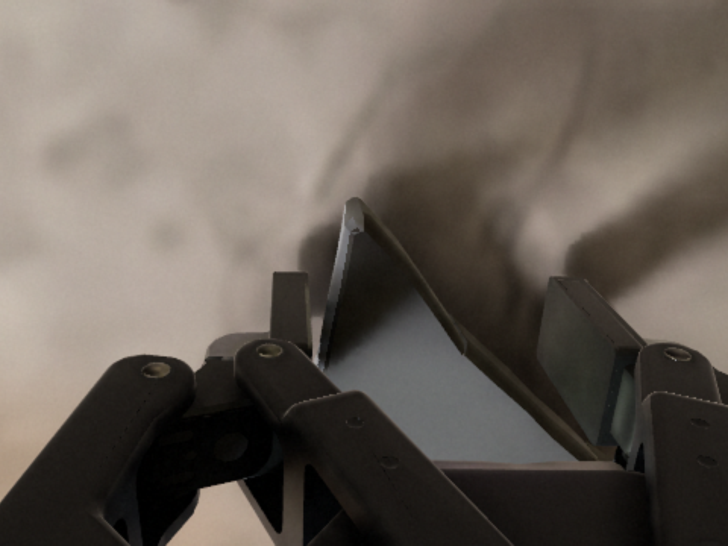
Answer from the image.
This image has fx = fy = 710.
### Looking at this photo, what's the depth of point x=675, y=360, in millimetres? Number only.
128

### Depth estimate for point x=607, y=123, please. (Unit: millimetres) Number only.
163

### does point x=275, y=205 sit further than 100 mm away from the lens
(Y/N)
Y

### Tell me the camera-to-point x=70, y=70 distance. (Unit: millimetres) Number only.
145

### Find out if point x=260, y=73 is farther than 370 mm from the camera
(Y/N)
N

